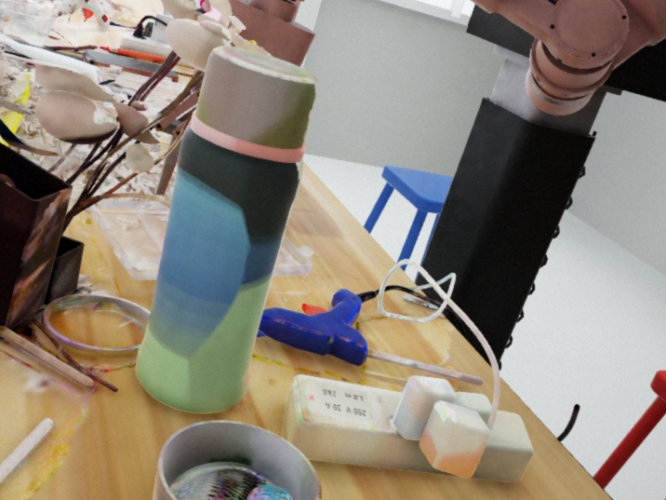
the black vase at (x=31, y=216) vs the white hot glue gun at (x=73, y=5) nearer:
black vase
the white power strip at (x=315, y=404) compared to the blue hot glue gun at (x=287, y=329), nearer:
white power strip
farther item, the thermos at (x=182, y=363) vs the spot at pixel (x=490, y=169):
spot at pixel (x=490, y=169)
